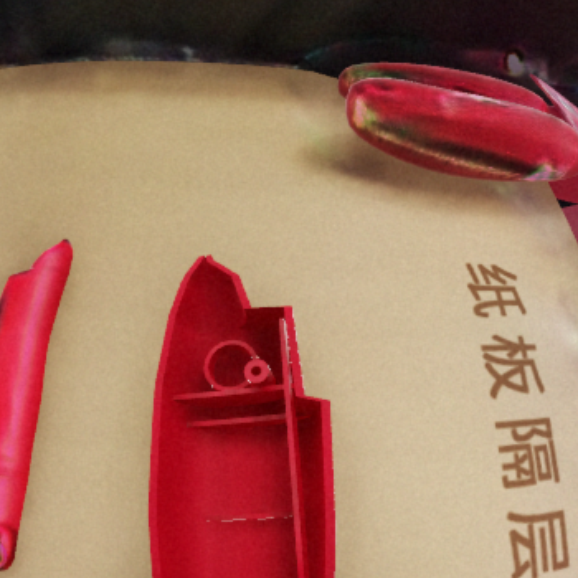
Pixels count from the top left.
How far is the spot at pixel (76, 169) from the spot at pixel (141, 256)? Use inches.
Somewhere around 2.4 inches.
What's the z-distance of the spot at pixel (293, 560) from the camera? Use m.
Maybe 0.100 meters.
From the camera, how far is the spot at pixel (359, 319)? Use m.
It's roughly 0.176 meters from the lens.
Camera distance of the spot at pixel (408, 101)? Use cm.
I'd say 18.6 centimeters.
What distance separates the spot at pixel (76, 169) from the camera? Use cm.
Approximately 20.0 centimeters.
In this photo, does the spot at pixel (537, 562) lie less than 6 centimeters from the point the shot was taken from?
No
